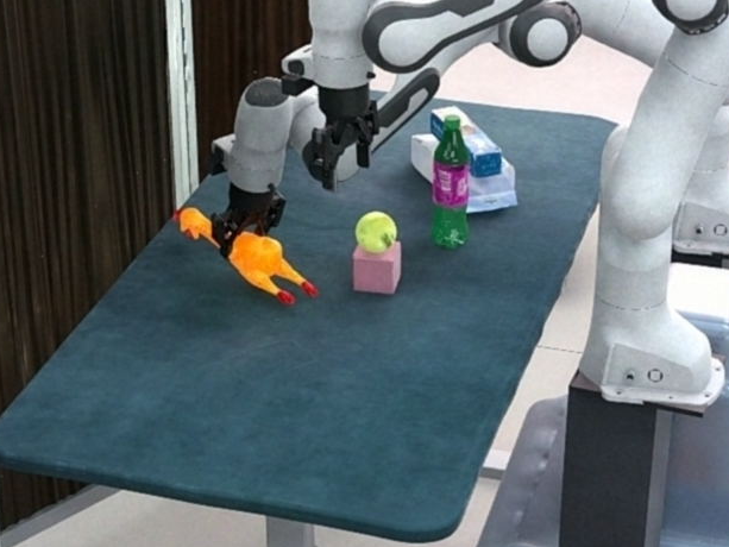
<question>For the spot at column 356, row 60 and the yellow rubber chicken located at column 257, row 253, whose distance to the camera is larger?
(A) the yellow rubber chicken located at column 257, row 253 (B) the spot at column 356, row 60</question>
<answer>A</answer>
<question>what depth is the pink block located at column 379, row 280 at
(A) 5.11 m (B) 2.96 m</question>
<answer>B</answer>
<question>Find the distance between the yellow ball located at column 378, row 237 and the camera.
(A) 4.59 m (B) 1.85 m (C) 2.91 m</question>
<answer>C</answer>
